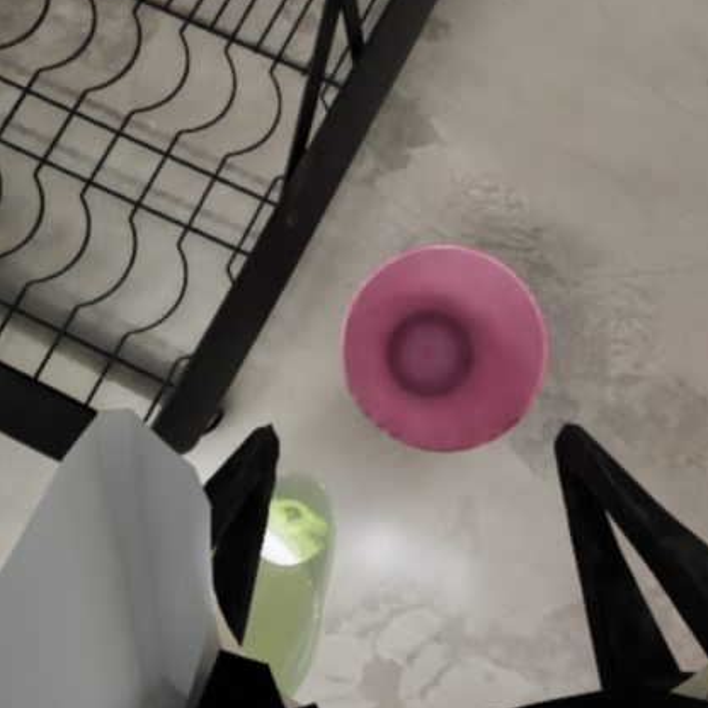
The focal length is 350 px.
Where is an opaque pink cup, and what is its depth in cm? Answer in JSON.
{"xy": [455, 337], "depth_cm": 23.2}
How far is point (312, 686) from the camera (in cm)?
21.6
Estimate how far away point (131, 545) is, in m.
0.015
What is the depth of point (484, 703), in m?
0.214
